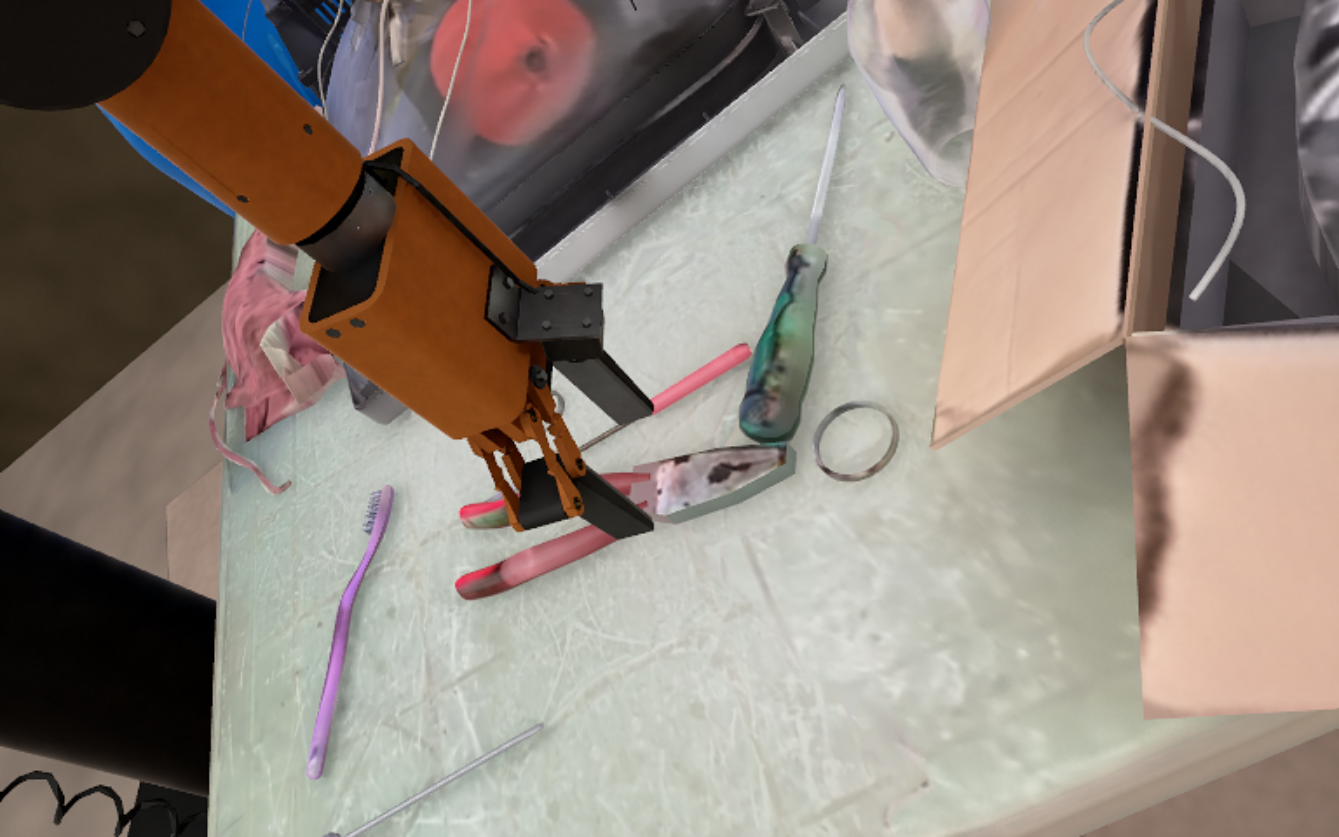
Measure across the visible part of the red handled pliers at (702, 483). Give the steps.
Physical span ~ 3.3 cm
Edges: (696, 453), (709, 514)
Apparent span = sqrt((709 - 696)**2 + (514 - 453)**2) = 62 px
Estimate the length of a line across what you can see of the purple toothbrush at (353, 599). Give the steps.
Physical span ~ 17.8 cm
Edges: (308, 775), (383, 486)
Apparent span = sqrt((383 - 308)**2 + (775 - 486)**2) = 299 px
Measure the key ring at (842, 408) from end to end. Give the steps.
Physical span ~ 4.3 cm
Edges: (824, 472), (887, 409)
Apparent span = sqrt((887 - 824)**2 + (472 - 409)**2) = 89 px
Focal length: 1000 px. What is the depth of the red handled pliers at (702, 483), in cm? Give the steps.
Depth = focal length * physical span / apparent span = 1000 * 3.3 / 62 = 53.2 cm
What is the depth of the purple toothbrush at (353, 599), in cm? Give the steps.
Depth = focal length * physical span / apparent span = 1000 * 17.8 / 299 = 59.5 cm
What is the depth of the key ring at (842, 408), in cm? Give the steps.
Depth = focal length * physical span / apparent span = 1000 * 4.3 / 89 = 48.3 cm
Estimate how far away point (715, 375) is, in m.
0.557
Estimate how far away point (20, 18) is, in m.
0.207
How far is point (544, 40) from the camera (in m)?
0.600
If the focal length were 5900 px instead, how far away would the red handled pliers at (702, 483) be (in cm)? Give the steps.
Depth = focal length * physical span / apparent span = 5900 * 3.3 / 62 = 314.0 cm
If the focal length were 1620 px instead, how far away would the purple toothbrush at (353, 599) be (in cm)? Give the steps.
Depth = focal length * physical span / apparent span = 1620 * 17.8 / 299 = 96.4 cm
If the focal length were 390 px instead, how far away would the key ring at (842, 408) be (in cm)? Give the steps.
Depth = focal length * physical span / apparent span = 390 * 4.3 / 89 = 18.8 cm
